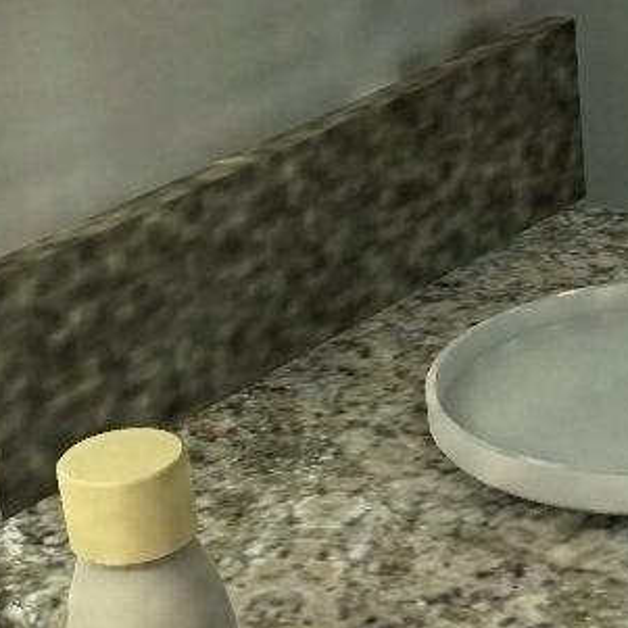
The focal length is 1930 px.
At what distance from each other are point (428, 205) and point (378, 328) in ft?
0.253

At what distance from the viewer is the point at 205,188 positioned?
87.8 cm

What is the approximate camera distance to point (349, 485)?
2.664 feet

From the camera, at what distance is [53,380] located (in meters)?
0.824

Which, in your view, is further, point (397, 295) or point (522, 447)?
point (397, 295)

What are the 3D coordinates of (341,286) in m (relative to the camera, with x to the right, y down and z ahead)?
(0.013, -0.013, 0.963)

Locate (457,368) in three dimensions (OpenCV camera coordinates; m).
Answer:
(0.065, 0.025, 0.882)

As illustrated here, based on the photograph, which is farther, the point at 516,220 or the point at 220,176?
the point at 516,220

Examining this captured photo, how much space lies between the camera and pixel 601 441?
31.80 inches

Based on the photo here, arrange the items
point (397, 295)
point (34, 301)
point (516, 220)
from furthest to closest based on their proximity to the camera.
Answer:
point (516, 220), point (397, 295), point (34, 301)

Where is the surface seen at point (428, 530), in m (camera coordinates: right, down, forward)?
(0.046, 0.086, 0.766)

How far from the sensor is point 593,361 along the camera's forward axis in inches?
34.84

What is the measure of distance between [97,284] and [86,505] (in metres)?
0.257

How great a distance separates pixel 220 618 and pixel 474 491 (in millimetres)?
205

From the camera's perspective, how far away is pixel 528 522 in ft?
2.502

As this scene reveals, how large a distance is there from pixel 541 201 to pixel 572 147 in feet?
0.129

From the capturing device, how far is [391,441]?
0.847 meters

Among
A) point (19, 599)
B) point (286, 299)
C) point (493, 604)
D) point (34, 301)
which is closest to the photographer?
point (493, 604)

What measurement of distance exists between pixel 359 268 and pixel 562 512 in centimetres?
24.0

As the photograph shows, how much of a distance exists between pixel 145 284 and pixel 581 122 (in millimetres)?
345

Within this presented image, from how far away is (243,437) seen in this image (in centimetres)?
87.0

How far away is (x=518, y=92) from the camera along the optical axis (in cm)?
105.2

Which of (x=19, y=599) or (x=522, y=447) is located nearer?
(x=19, y=599)
